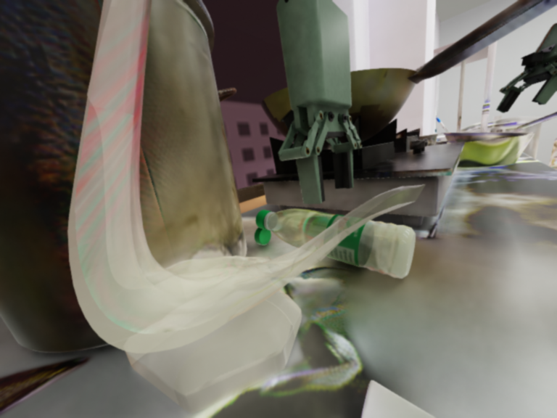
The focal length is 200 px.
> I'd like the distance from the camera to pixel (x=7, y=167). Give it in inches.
5.8 inches
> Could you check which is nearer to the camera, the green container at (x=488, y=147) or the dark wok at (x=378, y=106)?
the dark wok
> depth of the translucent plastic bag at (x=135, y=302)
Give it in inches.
4.3 inches
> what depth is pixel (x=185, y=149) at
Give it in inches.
8.2 inches
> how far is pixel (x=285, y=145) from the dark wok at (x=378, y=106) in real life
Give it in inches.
11.8 inches
